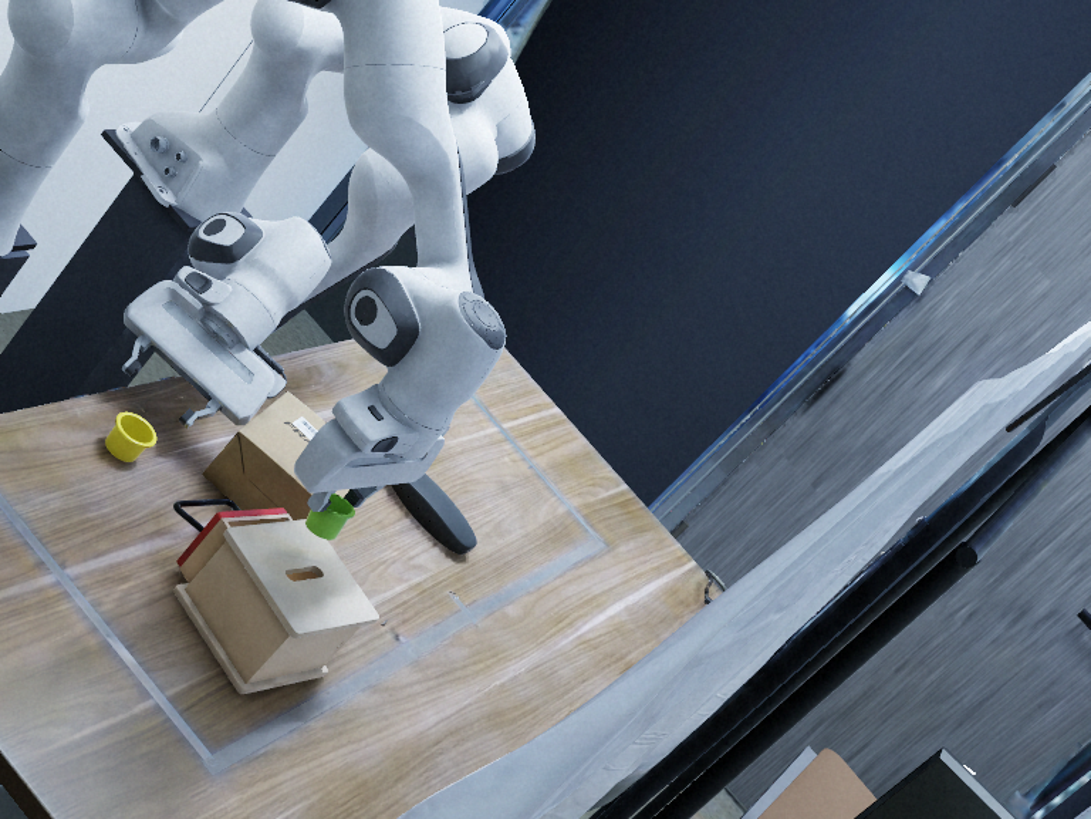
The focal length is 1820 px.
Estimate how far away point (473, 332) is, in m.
1.90
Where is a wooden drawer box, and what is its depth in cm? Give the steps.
Location: (247, 590)
Edge pixels: (205, 499), (323, 676)
Apparent size = sqrt((323 - 205)^2 + (676 - 499)^2) = 213 px
Physical size ≈ 25.0 cm
Distance = focal length * physical size / apparent size = 1820 * 25.0 / 213 = 213.6 cm
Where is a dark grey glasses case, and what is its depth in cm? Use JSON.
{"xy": [436, 511], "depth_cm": 248.1}
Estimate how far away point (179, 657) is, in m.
1.97
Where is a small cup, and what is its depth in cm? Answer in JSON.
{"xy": [326, 523], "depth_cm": 203.2}
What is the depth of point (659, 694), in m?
1.78
